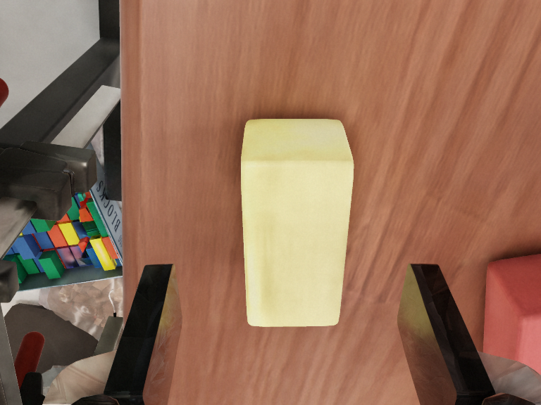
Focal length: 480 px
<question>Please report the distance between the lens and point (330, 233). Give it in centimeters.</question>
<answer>13.3</answer>
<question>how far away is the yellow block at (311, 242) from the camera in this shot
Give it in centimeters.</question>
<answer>13.5</answer>
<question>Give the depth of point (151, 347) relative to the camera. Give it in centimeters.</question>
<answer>9.6</answer>
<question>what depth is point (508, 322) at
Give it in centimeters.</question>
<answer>16.3</answer>
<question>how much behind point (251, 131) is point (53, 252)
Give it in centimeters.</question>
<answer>94.0</answer>
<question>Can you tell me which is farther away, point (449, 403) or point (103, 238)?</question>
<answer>point (103, 238)</answer>
